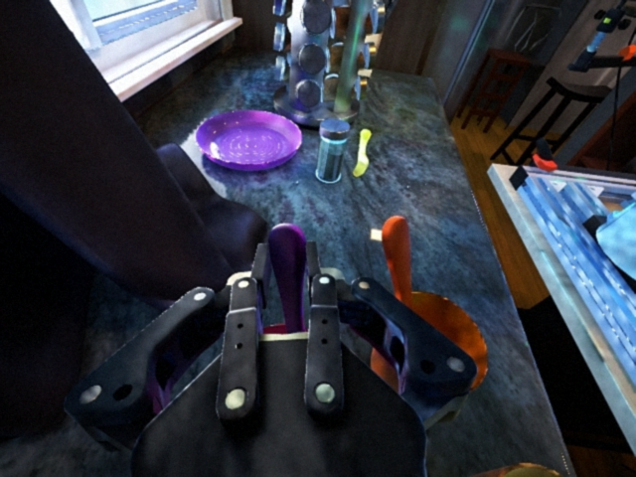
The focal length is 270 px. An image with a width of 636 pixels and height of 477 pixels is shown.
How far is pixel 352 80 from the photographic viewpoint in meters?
0.521

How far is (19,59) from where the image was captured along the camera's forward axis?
0.137m

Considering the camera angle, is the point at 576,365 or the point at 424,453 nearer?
the point at 424,453

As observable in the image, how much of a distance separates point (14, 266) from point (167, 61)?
1.586 ft

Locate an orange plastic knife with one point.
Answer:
(401, 251)

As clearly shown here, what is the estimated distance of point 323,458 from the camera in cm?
6.9

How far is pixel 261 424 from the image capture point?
7.5 centimetres

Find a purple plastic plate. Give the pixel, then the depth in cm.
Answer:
(256, 137), 51.1 cm

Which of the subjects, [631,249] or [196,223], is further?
[631,249]

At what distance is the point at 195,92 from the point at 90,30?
210mm

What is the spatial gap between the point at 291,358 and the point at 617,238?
0.515m

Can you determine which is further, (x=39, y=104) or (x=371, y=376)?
(x=39, y=104)

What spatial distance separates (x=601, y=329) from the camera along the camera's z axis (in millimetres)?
360

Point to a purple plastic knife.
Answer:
(290, 278)

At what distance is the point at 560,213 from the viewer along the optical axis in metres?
0.459

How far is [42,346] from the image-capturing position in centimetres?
20.9

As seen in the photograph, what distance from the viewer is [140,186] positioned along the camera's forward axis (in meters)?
0.194

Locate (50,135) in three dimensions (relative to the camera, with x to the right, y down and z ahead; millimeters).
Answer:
(-149, -57, 148)

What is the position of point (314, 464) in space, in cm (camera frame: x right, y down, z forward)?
(-0.1, 5.8, 6.8)

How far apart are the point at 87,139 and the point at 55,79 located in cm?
3.3
